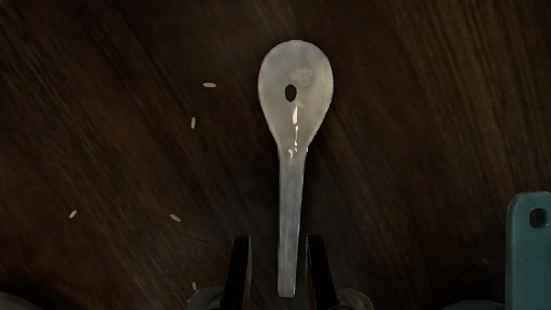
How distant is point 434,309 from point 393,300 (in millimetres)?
27

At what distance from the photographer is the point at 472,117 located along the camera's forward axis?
16.6 centimetres

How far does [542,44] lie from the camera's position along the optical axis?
0.16 metres

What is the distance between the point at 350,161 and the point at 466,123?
0.06 metres

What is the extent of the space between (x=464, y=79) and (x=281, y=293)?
157 mm

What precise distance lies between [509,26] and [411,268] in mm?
140

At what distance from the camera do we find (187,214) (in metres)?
0.18

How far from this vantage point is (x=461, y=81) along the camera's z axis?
0.16 metres

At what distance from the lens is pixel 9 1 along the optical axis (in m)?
0.15

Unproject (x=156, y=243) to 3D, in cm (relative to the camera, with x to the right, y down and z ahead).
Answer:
(-7.0, 5.3, 18.8)

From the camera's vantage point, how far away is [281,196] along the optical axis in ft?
0.56

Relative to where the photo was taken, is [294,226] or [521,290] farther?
[294,226]

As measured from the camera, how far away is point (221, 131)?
0.17m

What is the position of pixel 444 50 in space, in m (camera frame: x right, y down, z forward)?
(0.084, -0.052, 0.157)

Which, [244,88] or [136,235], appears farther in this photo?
[136,235]

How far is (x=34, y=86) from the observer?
0.16m

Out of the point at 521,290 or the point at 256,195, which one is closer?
the point at 521,290

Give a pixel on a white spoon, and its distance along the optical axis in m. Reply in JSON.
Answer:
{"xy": [300, 127], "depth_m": 0.165}
